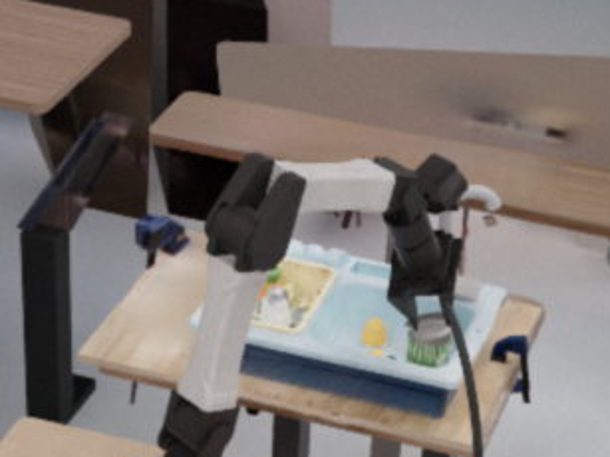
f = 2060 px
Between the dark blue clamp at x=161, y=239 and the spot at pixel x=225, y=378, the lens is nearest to the spot at pixel x=225, y=378.
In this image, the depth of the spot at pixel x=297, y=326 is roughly 2.9 metres.
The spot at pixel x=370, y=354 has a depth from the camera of 2.8 metres.
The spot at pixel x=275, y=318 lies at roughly 2.9 metres from the camera.
